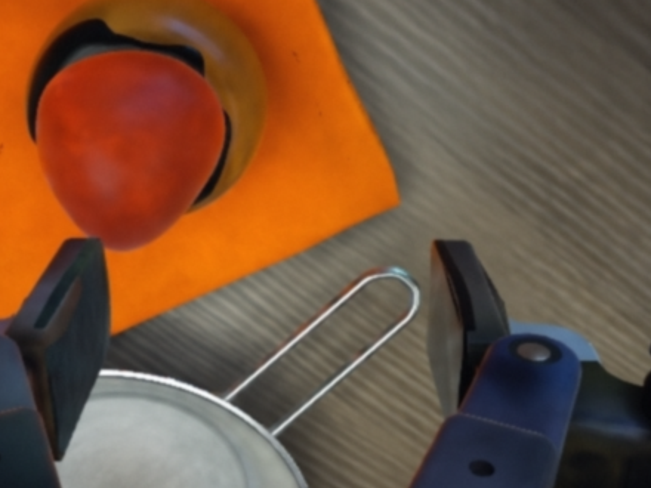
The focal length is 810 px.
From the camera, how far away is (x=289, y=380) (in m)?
0.280

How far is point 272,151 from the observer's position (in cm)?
23.0

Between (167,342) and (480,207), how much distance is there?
11.2cm

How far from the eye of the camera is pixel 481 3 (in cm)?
23.0

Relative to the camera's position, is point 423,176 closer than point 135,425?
Yes

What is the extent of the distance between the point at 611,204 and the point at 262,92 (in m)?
0.120

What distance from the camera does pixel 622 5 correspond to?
23.2 centimetres

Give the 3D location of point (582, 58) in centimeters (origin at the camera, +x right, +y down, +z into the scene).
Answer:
(7.5, -5.4, 23.8)

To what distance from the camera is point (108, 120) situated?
16.4cm

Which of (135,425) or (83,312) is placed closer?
(83,312)

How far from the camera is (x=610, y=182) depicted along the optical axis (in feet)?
0.835

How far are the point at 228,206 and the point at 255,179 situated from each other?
0.012 meters

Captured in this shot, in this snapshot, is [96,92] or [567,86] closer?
[96,92]

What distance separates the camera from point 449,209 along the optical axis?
0.839 feet

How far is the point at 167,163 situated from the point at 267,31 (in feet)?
0.202

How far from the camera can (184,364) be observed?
27.6cm

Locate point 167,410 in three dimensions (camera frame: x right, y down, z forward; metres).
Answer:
(-0.055, 0.058, 0.281)
